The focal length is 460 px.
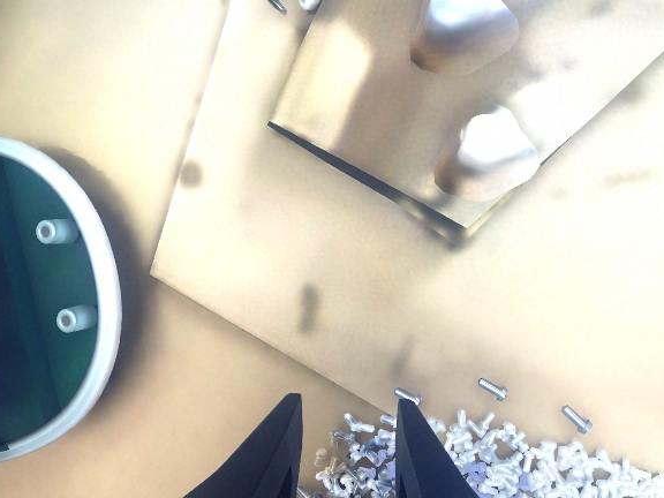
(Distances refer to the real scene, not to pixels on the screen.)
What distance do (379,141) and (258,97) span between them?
0.183 ft

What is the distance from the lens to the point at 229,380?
0.678 feet

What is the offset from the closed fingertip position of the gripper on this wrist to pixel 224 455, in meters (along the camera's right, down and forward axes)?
(-0.052, 0.055, 0.105)

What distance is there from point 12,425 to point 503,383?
0.203 m

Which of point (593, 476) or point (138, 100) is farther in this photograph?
point (138, 100)

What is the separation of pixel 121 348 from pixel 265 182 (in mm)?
107

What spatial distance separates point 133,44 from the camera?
8.25 inches

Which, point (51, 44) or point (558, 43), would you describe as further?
point (51, 44)

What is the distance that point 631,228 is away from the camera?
15.7 cm

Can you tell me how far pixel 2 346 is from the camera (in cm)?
19.8

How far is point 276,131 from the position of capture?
19.0cm

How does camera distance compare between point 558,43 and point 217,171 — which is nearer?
point 558,43

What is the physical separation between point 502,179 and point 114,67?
0.176 meters

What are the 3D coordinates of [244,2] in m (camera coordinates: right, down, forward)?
(-0.035, -0.101, 0.190)

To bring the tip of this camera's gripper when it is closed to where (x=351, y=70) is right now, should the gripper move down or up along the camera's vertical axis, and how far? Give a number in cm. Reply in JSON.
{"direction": "up", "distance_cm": 10.5}

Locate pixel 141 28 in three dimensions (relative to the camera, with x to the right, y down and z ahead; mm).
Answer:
(-85, -98, 208)

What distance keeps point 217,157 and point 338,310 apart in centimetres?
8.3

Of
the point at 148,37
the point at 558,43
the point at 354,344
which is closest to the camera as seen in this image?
the point at 558,43

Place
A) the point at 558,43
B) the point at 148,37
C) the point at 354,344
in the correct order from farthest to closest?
the point at 148,37
the point at 354,344
the point at 558,43

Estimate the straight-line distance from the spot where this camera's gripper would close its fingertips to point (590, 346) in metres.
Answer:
0.106

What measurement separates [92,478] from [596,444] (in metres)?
0.227

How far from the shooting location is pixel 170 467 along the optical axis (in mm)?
218

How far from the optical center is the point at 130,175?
214 millimetres

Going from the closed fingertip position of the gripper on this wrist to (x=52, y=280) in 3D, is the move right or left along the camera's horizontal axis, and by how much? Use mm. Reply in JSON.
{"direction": "left", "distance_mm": 120}

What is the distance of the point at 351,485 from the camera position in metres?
0.189

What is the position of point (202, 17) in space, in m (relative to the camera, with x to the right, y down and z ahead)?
(-0.055, -0.099, 0.200)

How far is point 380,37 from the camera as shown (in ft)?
0.558
